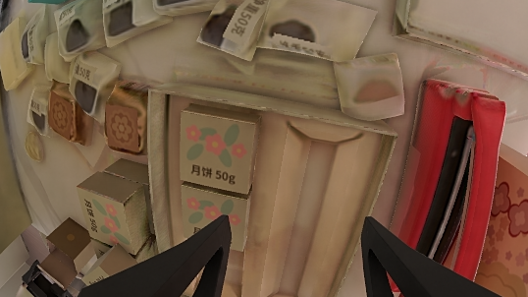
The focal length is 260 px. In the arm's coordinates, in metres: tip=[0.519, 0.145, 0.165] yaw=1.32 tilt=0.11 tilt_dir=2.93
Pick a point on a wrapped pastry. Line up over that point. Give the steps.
Wrapped pastry: at (371, 84)
Going straight down, the gripper lands at: (301, 121)
Error right in the picture ~ 0.076 m
Error up in the picture ~ 0.047 m
Picture right, in the arm's axes = (cos(yaw), sin(yaw)) = (cos(1.32), sin(1.32)) = (0.248, 0.969)
Picture up, in the arm's axes = (-sin(yaw), cos(yaw)) = (-0.969, 0.248)
Move = error right * picture right + error up * picture up = 0.076 * (0.248, 0.969) + 0.047 * (-0.969, 0.248) = (-0.027, 0.085) m
Target = tip + move = (0.519, 0.145) + (-0.027, 0.085) = (0.492, 0.230) m
Length of the move = sqrt((-0.027)**2 + 0.085**2) = 0.089 m
Lined up before the move (within 0.02 m)? 0.089 >= 0.02, so no
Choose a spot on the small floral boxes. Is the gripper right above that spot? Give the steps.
Small floral boxes: at (208, 131)
Going straight down, the gripper lands at: (301, 121)
Error right in the picture ~ -0.100 m
Error up in the picture ~ -0.007 m
Picture right, in the arm's axes = (cos(yaw), sin(yaw)) = (cos(1.32), sin(1.32)) = (0.248, 0.969)
Picture up, in the arm's axes = (-sin(yaw), cos(yaw)) = (-0.969, 0.248)
Move = error right * picture right + error up * picture up = -0.100 * (0.248, 0.969) + (-0.007) * (-0.969, 0.248) = (-0.018, -0.099) m
Target = tip + move = (0.519, 0.145) + (-0.018, -0.099) = (0.501, 0.046) m
Length of the move = sqrt((-0.018)**2 + (-0.099)**2) = 0.101 m
Lined up (within 0.02 m)? 0.101 >= 0.02, so no
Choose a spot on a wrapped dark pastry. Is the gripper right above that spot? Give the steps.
Wrapped dark pastry: at (349, 26)
Going straight down, the gripper lands at: (301, 121)
Error right in the picture ~ 0.052 m
Error up in the picture ~ 0.112 m
Picture right, in the arm's axes = (cos(yaw), sin(yaw)) = (cos(1.32), sin(1.32)) = (0.248, 0.969)
Picture up, in the arm's axes = (-sin(yaw), cos(yaw)) = (-0.969, 0.248)
Move = error right * picture right + error up * picture up = 0.052 * (0.248, 0.969) + 0.112 * (-0.969, 0.248) = (-0.096, 0.078) m
Target = tip + move = (0.519, 0.145) + (-0.096, 0.078) = (0.423, 0.223) m
Length of the move = sqrt((-0.096)**2 + 0.078**2) = 0.124 m
Lined up (within 0.02 m)? 0.124 >= 0.02, so no
